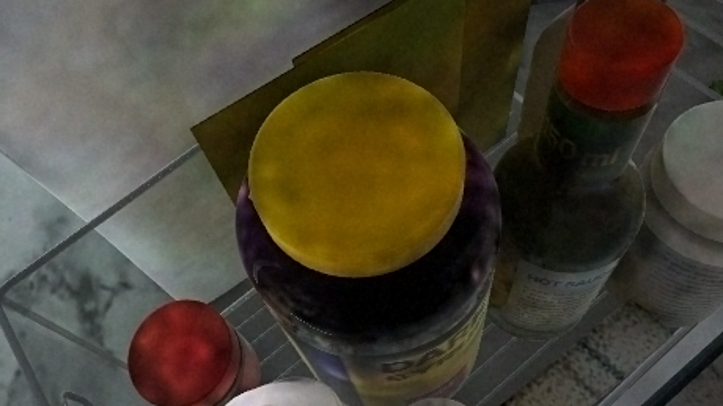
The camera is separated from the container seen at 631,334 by 0.28 m.
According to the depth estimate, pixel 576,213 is 0.20 m from the camera.
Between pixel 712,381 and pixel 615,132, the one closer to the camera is pixel 615,132.
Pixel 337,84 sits 0.18 m from the camera.
